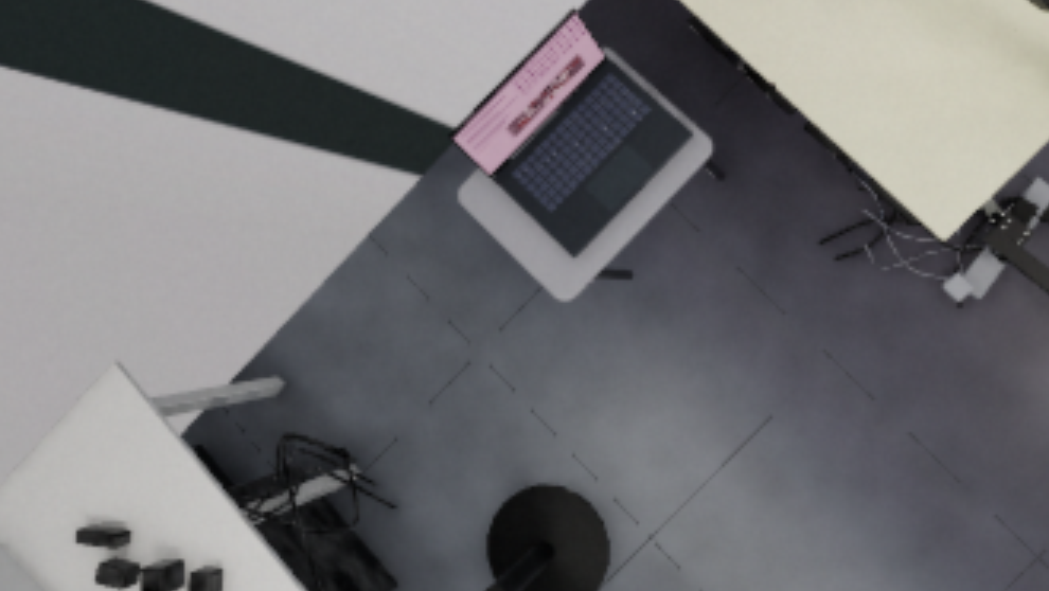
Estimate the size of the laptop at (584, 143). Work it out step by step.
True span: about 33.3 cm
Edge pixels: (511, 73), (636, 193)
Apparent span = sqrt((636 - 511)^2 + (193 - 73)^2) = 173 px
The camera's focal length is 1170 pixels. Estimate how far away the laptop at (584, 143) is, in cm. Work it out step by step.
Distance = focal length * true span / apparent span = 1170 * 33.3 / 173 = 225.2 cm
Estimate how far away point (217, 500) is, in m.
2.304
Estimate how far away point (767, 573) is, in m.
2.671
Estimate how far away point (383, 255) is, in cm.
300.0
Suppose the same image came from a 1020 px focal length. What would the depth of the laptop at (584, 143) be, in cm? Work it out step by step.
Distance = focal length * true span / apparent span = 1020 * 33.3 / 173 = 196.3 cm
